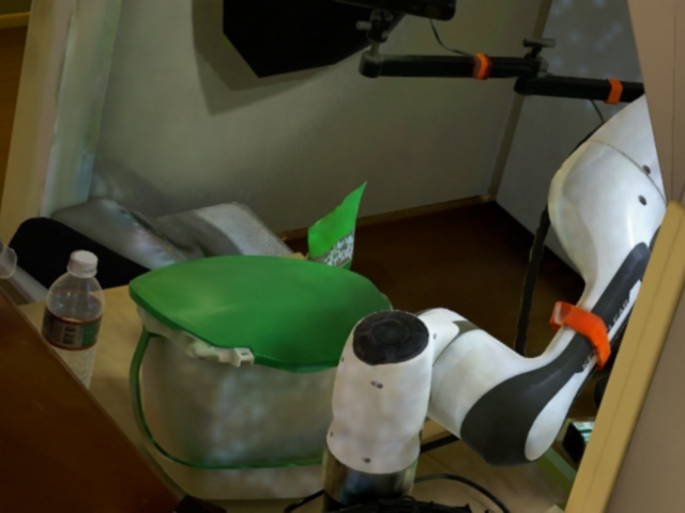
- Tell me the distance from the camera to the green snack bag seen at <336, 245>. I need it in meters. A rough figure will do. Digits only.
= 2.6
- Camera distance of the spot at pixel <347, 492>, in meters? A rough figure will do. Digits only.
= 2.1
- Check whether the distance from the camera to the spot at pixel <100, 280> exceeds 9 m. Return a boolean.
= false
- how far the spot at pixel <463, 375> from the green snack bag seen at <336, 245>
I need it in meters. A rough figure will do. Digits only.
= 0.6
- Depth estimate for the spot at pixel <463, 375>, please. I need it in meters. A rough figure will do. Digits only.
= 2.1
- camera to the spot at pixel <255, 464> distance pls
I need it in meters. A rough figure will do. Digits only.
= 2.4
